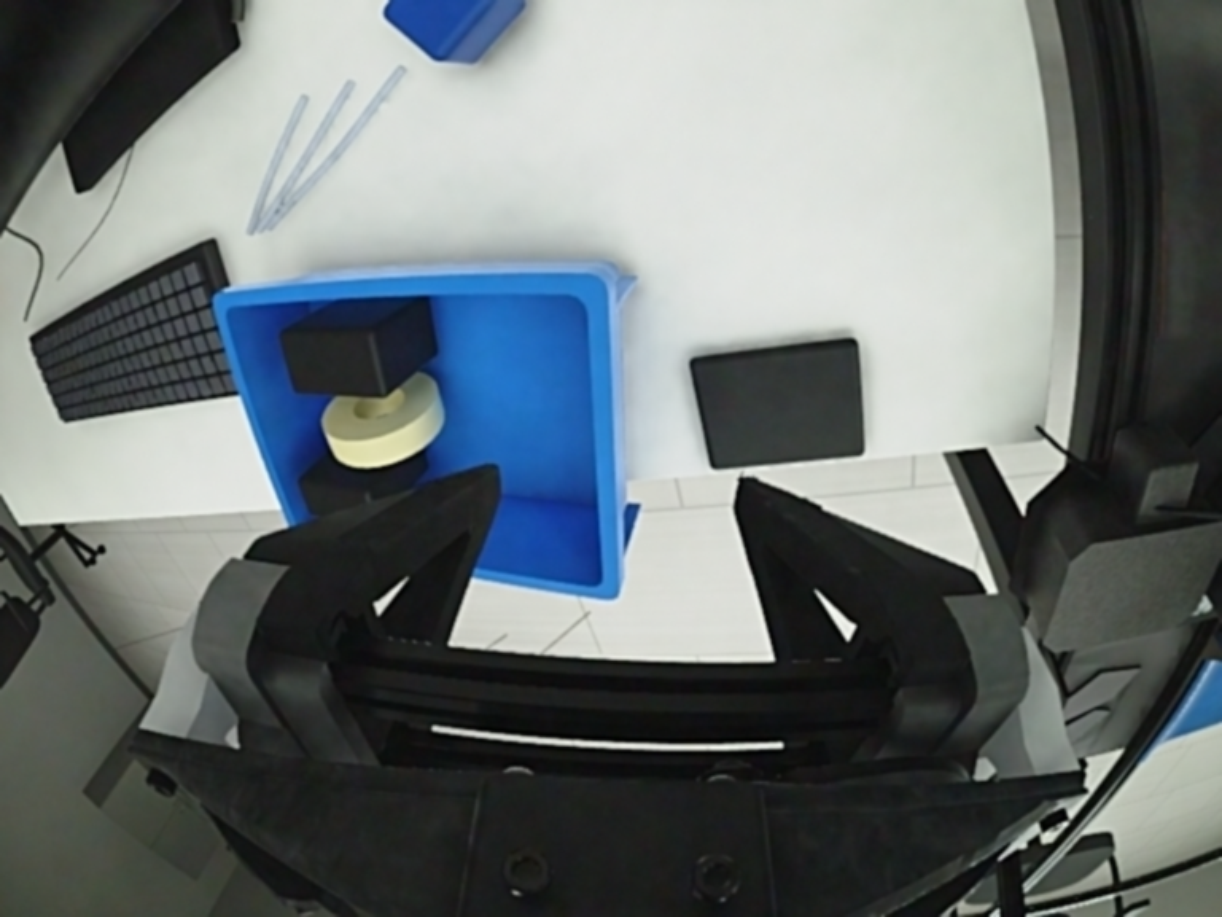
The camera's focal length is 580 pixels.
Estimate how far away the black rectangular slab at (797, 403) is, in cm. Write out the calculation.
True size ≈ 8.9 cm
Edge pixels: (698, 414), (862, 396)
Apparent size = sqrt((862 - 698)^2 + (414 - 396)^2) = 165 px
Distance = focal length * true size / apparent size = 580 * 8.9 / 165 = 31.3 cm
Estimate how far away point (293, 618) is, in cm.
7.5
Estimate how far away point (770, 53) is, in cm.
21.1
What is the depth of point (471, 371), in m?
0.34
